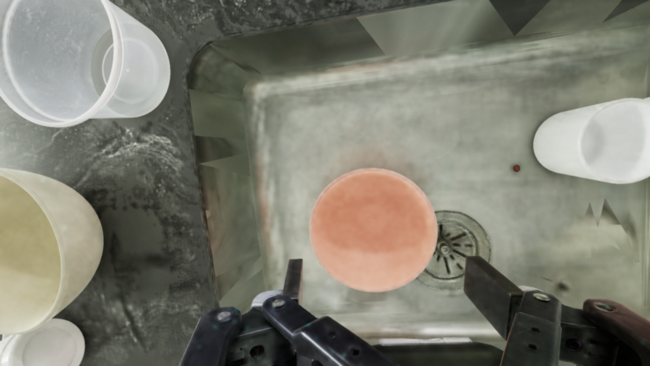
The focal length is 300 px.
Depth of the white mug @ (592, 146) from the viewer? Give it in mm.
359
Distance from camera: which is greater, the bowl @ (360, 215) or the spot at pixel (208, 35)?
bowl @ (360, 215)
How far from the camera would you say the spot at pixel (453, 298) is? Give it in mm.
417
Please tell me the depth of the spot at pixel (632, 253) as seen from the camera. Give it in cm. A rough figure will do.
37
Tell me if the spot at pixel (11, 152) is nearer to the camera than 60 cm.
Yep.
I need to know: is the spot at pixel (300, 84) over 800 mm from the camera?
Nope.
